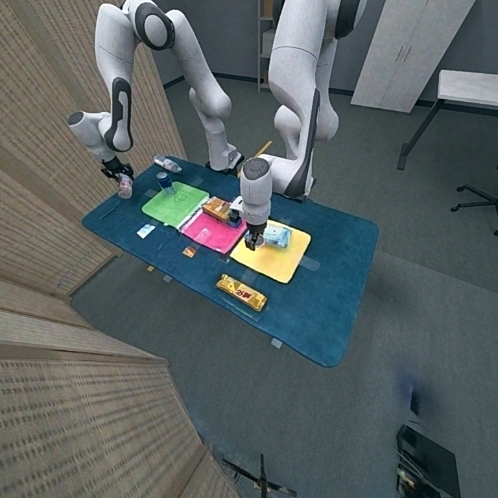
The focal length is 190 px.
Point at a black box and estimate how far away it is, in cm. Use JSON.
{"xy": [434, 468], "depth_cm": 92.5}
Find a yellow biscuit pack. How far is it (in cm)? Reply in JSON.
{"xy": [251, 301], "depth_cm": 68.9}
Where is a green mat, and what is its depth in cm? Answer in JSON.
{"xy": [168, 209], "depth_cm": 102.3}
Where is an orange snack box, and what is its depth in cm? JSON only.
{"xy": [220, 207], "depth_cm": 90.7}
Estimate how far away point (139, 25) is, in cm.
58.2
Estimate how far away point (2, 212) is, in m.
1.01
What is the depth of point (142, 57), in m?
1.21
